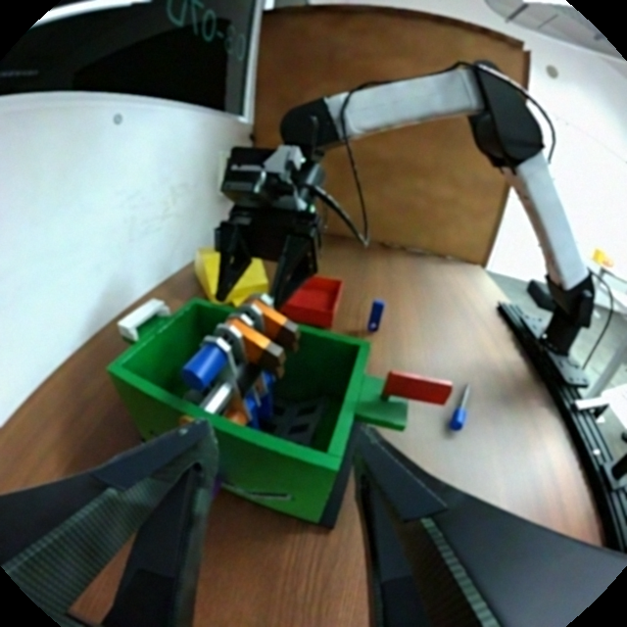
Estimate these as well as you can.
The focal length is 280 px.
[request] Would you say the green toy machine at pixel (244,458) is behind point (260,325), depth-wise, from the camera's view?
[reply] no
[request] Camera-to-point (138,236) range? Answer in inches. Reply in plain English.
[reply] About 16.6 inches.
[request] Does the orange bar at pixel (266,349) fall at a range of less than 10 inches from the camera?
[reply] yes
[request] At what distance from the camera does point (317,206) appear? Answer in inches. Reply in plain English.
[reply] Close to 33.5 inches.
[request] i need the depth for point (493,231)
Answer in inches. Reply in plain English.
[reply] It's 28.8 inches away.
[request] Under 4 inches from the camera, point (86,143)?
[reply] no
